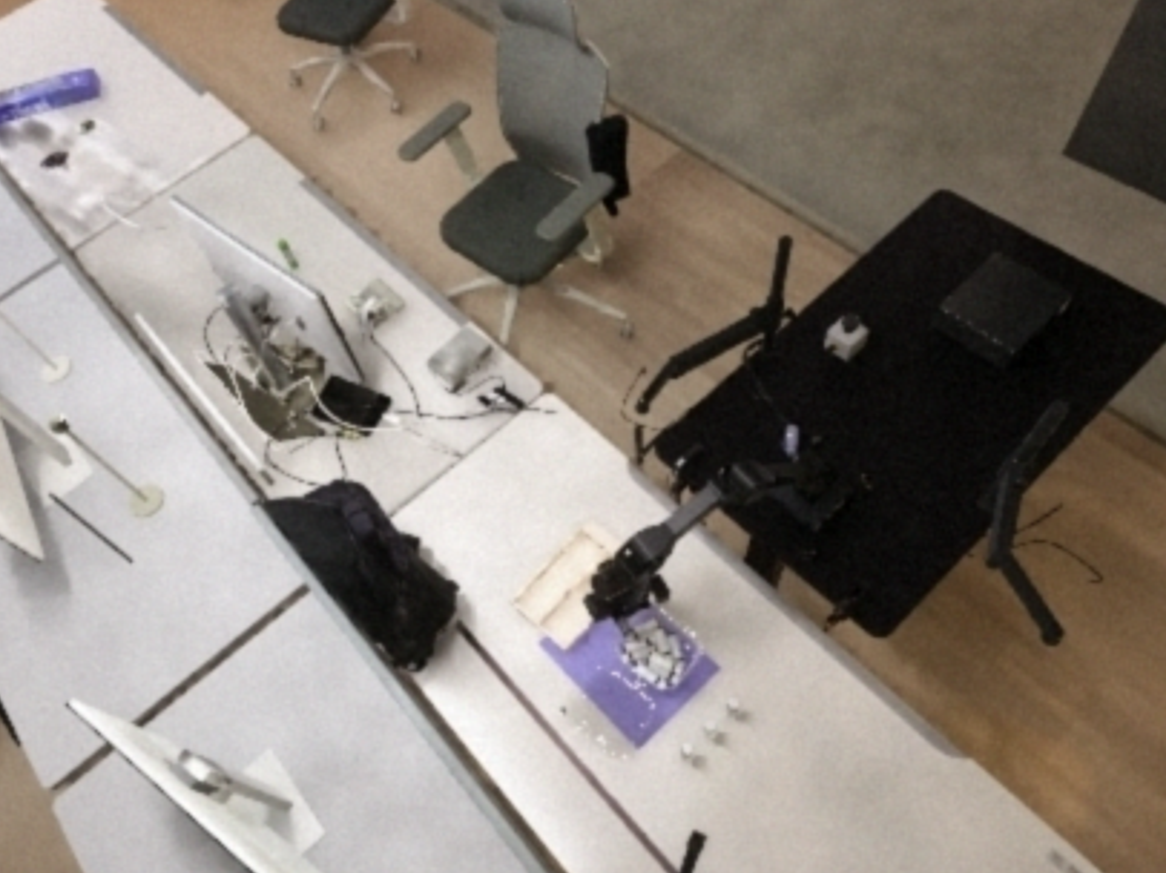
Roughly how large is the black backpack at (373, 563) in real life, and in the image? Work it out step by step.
Real size ≈ 45.1 cm
Opposite edges: (308, 491), (439, 636)
Apparent size = √((439 - 308)² + (636 - 491)²) = 195 px
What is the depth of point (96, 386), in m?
2.668
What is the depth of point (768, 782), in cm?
181.3
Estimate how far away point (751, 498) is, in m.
1.742
